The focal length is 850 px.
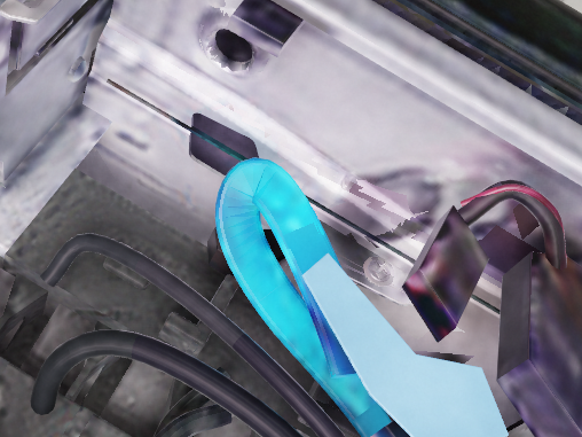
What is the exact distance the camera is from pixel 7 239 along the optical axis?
0.181m

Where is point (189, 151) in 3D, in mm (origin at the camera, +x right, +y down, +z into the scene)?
(-24, -16, 203)

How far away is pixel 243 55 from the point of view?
182mm

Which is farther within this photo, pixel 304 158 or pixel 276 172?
pixel 304 158

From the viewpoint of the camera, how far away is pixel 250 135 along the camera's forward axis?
19.1 cm

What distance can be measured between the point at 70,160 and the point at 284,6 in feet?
0.234

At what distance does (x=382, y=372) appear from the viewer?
12.7cm

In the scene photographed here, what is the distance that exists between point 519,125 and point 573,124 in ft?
0.040

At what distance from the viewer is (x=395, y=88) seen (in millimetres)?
171

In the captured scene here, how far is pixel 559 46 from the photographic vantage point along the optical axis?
0.543 feet

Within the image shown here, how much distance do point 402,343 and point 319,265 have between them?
0.018 m

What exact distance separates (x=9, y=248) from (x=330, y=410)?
7.6 cm

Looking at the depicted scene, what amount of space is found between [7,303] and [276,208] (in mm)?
63

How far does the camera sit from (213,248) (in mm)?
188

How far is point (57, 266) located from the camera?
0.568 feet

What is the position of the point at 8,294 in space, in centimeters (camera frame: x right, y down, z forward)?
(-6.2, 1.7, 18.1)

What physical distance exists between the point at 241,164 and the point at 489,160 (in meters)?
0.052

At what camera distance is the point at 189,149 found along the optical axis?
202 millimetres

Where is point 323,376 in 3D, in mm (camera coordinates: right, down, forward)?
(6, 32, 169)
